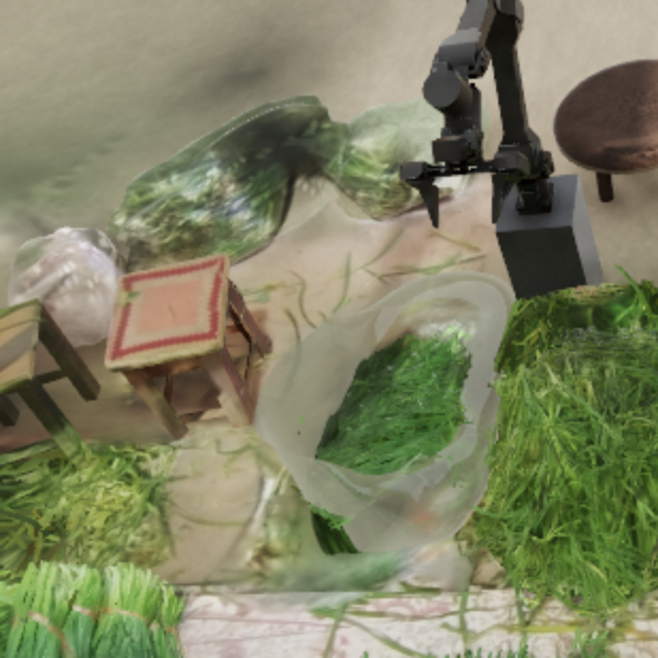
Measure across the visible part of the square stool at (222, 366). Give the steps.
Actual size: about 29.9 cm
Edge pixels: (160, 420), (262, 332)
Apparent size = sqrt((262 - 160)^2 + (420 - 332)^2) = 135 px
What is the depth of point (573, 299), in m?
2.122
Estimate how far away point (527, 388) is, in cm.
200.3
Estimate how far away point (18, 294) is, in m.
2.669
